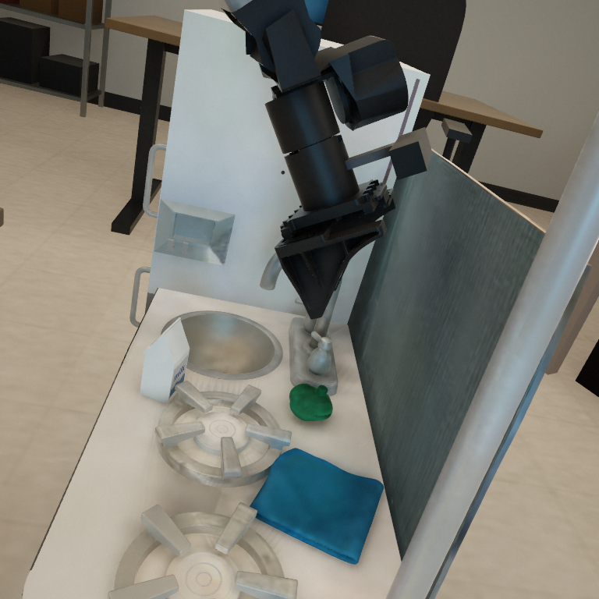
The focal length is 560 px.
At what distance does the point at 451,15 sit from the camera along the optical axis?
189.0cm

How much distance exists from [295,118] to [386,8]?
1.68 metres

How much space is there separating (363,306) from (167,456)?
459mm

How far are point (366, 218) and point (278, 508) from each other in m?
0.29

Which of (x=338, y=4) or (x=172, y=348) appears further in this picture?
(x=338, y=4)

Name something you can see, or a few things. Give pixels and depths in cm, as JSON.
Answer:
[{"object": "milk carton", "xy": [161, 355], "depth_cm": 58.1}, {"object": "tap handle", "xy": [321, 358], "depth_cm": 68.5}, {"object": "spout", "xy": [268, 278], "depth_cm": 68.4}, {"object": "blue cloth", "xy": [327, 525], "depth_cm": 50.3}, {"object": "green pepper", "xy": [319, 406], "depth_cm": 62.2}, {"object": "grey bar handle", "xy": [147, 206], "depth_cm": 81.6}]

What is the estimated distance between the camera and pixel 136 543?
437mm

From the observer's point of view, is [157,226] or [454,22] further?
[454,22]

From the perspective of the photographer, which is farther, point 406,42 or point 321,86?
point 406,42

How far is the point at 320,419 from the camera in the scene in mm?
626

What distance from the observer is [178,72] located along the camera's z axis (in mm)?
690

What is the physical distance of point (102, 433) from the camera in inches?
21.47

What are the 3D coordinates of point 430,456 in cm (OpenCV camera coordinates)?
(11.7, 14.0, 49.6)

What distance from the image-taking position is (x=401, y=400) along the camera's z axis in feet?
2.01

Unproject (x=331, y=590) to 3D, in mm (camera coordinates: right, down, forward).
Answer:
(26, 237, 454)

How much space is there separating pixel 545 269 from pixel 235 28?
54.0 cm

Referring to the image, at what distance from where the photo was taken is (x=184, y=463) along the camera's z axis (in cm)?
52.1

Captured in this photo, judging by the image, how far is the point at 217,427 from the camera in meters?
0.57
